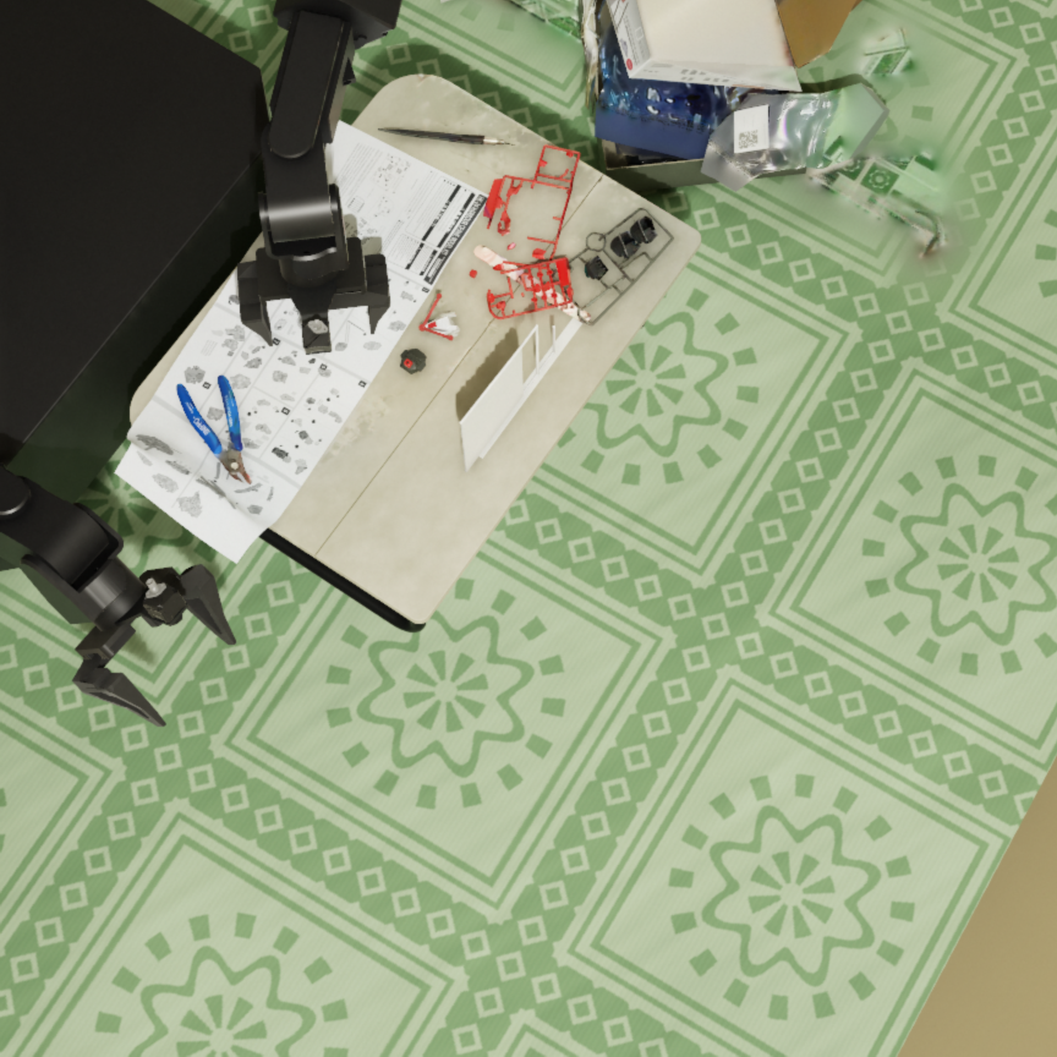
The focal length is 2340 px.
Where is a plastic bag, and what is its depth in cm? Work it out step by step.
Position in the image: (751, 126)
Edge pixels: (706, 151), (884, 104)
Apparent size = √((884 - 706)² + (151 - 104)²) = 184 px
Physical size ≈ 21.1 cm
Depth = focal length · physical size / apparent size = 2340 · 21.1 / 184 = 268.3 cm
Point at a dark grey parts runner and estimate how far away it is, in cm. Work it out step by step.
Position in the image: (628, 241)
Edge pixels: (586, 237), (634, 283)
Apparent size = √((634 - 586)² + (283 - 237)²) = 66 px
Physical size ≈ 7.2 cm
Depth = focal length · physical size / apparent size = 2340 · 7.2 / 66 = 255.3 cm
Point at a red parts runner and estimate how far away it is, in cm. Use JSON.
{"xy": [496, 200], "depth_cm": 243.5}
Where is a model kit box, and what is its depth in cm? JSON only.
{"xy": [704, 23], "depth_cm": 260.4}
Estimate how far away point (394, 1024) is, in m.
2.349
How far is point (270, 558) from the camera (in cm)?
252.9
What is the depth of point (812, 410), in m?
2.612
